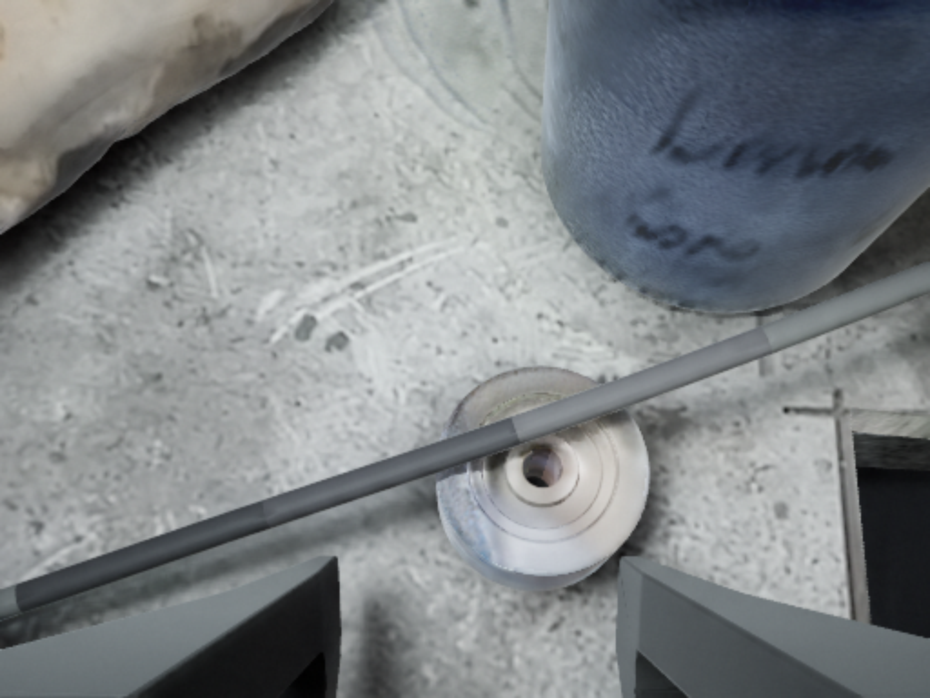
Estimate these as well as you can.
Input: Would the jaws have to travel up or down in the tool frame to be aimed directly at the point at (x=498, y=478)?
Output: up
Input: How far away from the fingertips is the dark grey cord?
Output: 43mm
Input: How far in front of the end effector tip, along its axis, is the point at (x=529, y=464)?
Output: 21mm
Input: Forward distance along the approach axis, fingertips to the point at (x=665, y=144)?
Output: 7mm
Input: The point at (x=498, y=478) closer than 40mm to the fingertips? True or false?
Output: true
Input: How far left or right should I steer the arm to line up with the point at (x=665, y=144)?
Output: right: 23mm
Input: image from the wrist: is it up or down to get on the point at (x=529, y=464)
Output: up
